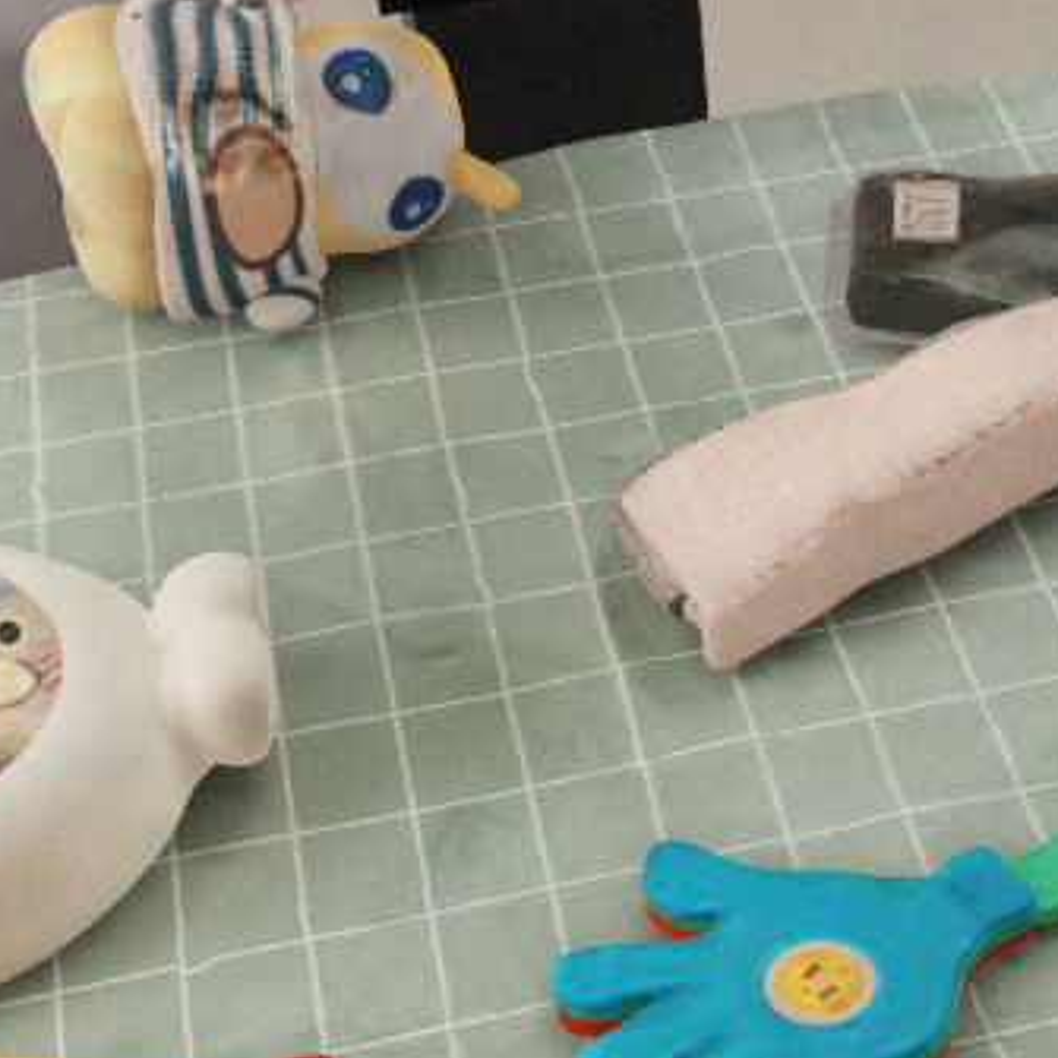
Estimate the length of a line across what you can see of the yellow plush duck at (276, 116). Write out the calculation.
Physical span ≈ 16.1 cm
Edge pixels: (69, 230), (422, 37)
Apparent span = √((422 - 69)² + (230 - 37)²) = 402 px
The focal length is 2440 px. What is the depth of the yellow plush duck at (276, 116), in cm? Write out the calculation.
Depth = focal length · physical span / apparent span = 2440 · 16.1 / 402 = 97.7 cm
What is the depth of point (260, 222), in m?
0.96
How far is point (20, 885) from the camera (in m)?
0.74
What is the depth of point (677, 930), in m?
0.75
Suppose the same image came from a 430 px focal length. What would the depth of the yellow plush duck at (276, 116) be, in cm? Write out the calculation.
Depth = focal length · physical span / apparent span = 430 · 16.1 / 402 = 17.2 cm
